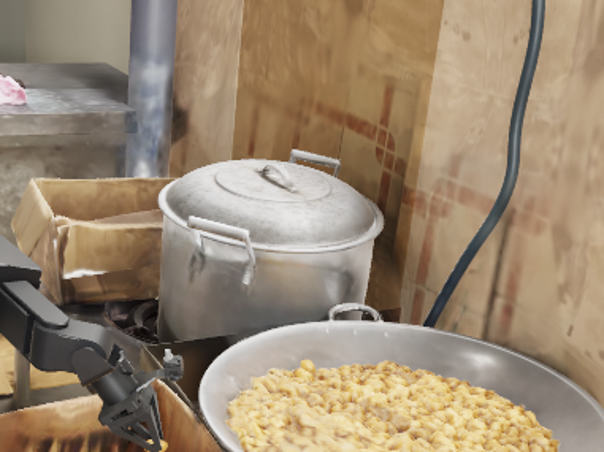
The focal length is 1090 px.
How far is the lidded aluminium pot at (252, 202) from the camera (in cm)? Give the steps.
Physical size ≈ 38.7 cm
Endpoints: (165, 196), (373, 211)
Apparent size = √((373 - 165)² + (211 - 196)²) = 209 px
Distance from the camera = focal length × physical size / apparent size = 1090 × 38.7 / 209 = 201.8 cm
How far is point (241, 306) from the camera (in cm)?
192.2
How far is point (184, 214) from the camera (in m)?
1.939
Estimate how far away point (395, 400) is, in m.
1.757
